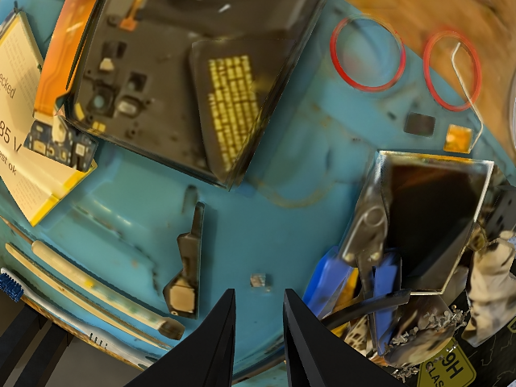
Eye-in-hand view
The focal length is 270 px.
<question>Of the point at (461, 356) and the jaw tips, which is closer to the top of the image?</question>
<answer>The jaw tips.</answer>
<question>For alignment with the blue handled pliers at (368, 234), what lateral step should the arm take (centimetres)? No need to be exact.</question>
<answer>Right: 4cm.</answer>
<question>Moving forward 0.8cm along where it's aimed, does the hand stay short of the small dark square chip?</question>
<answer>Yes.</answer>
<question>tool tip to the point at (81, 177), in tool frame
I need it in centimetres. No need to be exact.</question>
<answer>Left: 8cm, up: 5cm, forward: 2cm.</answer>
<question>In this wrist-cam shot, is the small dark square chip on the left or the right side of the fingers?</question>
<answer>Right.</answer>
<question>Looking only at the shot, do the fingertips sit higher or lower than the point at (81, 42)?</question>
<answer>Lower.</answer>
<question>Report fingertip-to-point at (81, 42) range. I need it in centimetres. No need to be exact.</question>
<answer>13cm.</answer>
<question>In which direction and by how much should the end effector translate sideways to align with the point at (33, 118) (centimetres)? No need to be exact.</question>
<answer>Left: 10cm.</answer>
